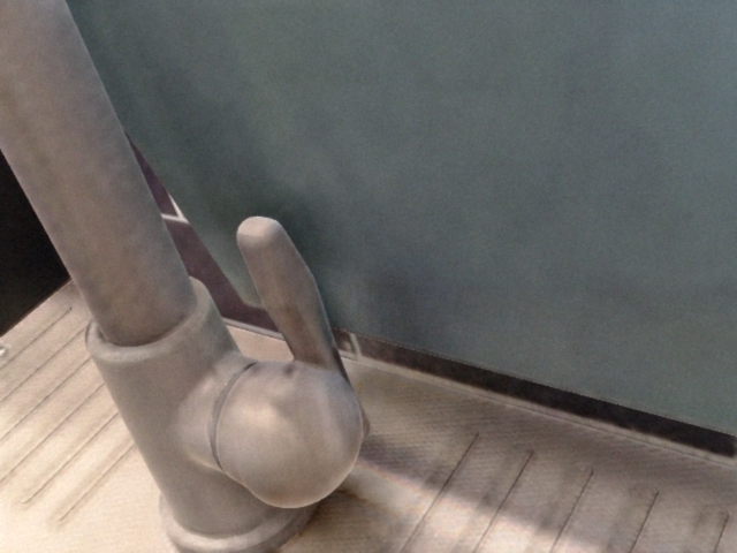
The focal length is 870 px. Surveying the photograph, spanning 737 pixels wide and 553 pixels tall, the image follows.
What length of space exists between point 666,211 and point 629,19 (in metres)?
0.037

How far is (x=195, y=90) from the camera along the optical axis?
0.660 ft

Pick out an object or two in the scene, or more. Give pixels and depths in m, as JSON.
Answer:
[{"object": "tap lever", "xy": [298, 409], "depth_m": 0.209}, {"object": "faucet", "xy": [38, 55], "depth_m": 0.173}]

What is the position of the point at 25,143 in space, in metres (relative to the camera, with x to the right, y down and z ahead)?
(-0.071, -0.028, 0.182)

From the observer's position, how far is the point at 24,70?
17.3cm

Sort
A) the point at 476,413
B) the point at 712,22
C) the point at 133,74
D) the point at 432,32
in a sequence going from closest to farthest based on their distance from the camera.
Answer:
the point at 712,22 < the point at 432,32 < the point at 133,74 < the point at 476,413

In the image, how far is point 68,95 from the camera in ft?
0.591

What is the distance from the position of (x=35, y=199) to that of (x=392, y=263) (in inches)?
3.22

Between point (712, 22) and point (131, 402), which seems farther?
point (131, 402)

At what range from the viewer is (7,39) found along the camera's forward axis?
169mm

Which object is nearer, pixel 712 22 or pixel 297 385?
pixel 712 22

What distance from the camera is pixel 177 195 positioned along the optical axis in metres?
0.240

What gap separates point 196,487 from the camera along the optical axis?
0.238 meters

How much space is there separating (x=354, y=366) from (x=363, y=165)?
0.128 meters

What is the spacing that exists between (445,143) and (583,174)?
0.028m

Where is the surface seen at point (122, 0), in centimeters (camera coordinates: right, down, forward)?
(-5.4, -6.1, 19.2)

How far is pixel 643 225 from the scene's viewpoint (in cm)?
15.7

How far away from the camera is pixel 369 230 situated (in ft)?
0.668
